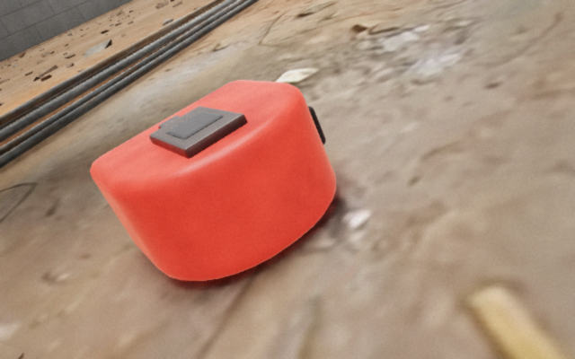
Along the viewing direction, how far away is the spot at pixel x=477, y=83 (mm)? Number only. 192
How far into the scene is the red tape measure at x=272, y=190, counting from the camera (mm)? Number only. 136
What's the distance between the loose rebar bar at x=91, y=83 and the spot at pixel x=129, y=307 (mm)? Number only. 514
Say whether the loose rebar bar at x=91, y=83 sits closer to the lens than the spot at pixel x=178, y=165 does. Nope
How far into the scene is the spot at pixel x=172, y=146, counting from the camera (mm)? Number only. 139
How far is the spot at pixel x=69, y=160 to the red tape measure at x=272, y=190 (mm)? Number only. 222
